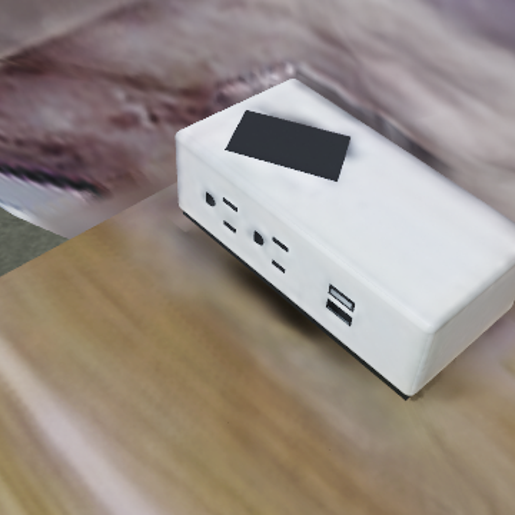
Estimate the white box @ x=412, y=253's real width, not how big it looks in the image. (Unit: m) Just the number. 0.080
i need the depth for the white box @ x=412, y=253
(Unit: m) Just the number. 0.282
Let me know the length of the white box @ x=412, y=253. (Unit: m) Just the number. 0.144
